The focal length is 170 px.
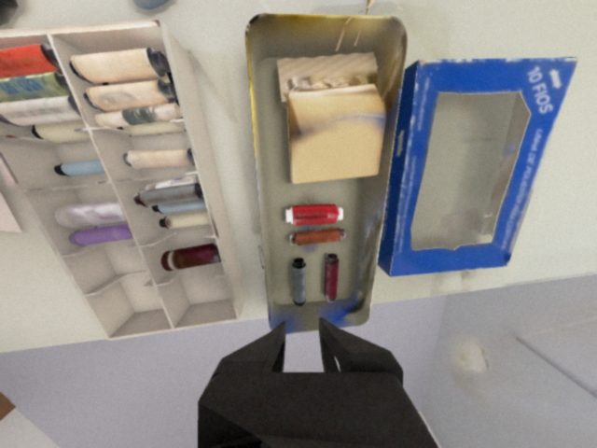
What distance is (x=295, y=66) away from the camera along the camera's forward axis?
137 mm

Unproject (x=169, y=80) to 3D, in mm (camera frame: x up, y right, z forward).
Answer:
(111, -100, 134)

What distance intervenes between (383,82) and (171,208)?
21.9 cm

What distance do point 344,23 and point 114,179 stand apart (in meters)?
0.202

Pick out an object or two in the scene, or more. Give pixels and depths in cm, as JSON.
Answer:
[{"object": "cream thread spool", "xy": [145, 63], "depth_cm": 11.8}, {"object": "maroon thread spool", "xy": [329, 269], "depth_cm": 19.7}, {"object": "large white thread spool", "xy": [62, 214], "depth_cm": 14.4}]

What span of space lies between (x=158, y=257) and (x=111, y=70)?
14.7 centimetres

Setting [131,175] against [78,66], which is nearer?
[78,66]

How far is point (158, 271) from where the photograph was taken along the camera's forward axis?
0.553ft

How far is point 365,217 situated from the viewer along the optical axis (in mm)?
187

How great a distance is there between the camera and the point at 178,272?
0.183 meters

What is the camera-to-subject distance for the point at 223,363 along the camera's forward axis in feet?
0.225

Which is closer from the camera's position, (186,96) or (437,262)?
(186,96)

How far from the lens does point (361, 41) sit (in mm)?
133

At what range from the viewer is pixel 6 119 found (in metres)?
0.122

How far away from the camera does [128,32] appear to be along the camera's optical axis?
11.3 centimetres

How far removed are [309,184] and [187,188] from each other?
0.369ft

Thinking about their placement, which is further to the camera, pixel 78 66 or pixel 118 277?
pixel 118 277

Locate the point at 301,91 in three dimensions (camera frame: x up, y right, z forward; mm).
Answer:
(104, 3, 135)
